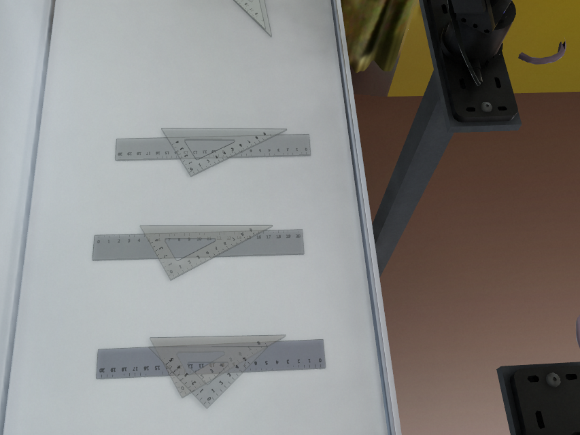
Prompt: How far does the camera sit from the stacked long set square near (186,342), in centimeters? Digits only.
Response: 59.6

Prompt: At what distance from the camera does the clear ruler near (251,246) appear, in centimeters? Digits only.
Response: 64.5

Prompt: distance camera pixel (134,378)
Measure in centimeters. Digits only.
Response: 58.3

Prompt: Let me know the depth of pixel (306,399). Measure in centimeters. Digits only.
Response: 58.4

Prompt: Pixel (17,363) or pixel (443,86): which one is nearer the camera?
Response: pixel (17,363)

